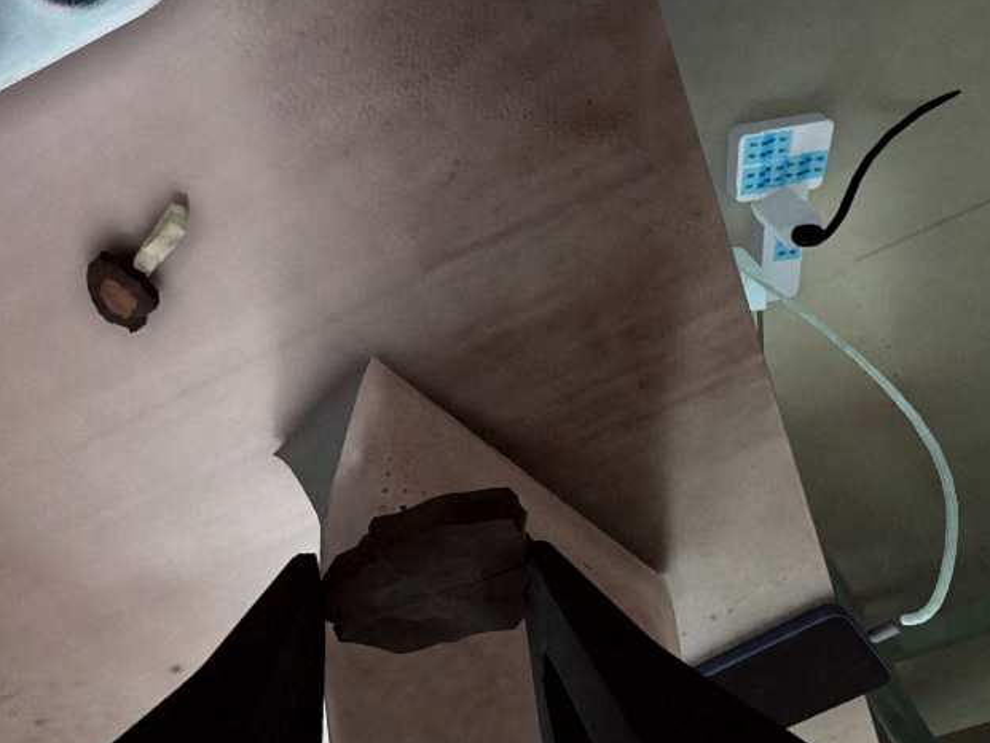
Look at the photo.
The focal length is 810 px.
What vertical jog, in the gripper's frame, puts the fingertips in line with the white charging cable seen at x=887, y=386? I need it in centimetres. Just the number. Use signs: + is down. 14.3
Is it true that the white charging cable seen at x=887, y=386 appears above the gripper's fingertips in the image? yes
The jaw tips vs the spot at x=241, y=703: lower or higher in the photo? higher
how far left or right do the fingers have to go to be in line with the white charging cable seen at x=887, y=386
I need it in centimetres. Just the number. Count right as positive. 27.5
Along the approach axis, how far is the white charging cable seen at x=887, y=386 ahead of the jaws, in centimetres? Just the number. 30.1
